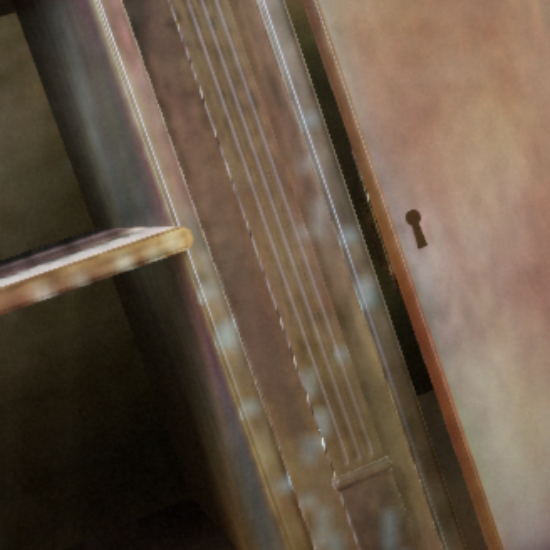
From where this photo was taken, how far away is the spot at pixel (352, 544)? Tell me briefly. That's 39.4 cm.
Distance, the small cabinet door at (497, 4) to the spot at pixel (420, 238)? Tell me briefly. Roughly 7.4 cm in a straight line.
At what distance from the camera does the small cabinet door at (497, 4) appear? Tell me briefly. Around 39.7 cm.
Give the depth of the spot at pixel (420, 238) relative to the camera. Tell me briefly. Roughly 38.8 cm.
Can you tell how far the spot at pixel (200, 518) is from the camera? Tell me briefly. Maybe 58.4 cm.
